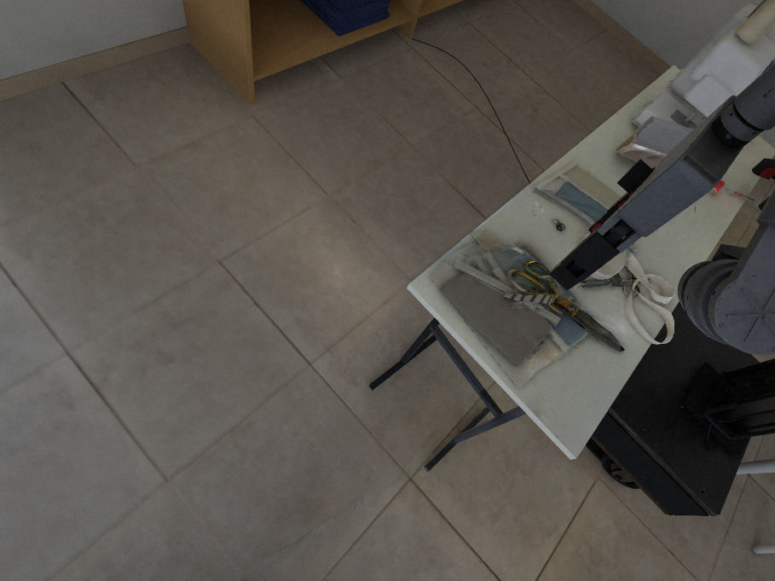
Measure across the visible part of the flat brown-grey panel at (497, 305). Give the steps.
Real span ≈ 20.1 cm
Opposite edges: (453, 265), (539, 343)
Apparent span = √((539 - 453)² + (343 - 265)²) = 116 px
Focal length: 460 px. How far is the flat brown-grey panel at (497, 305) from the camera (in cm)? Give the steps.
Distance from the camera = focal length · real span / apparent span = 460 · 20.1 / 116 = 79.7 cm
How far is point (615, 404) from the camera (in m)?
1.20
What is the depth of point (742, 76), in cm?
97.4
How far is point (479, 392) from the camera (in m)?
1.16
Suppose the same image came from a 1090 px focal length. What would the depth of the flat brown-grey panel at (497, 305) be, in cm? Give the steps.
Distance from the camera = focal length · real span / apparent span = 1090 · 20.1 / 116 = 188.9 cm
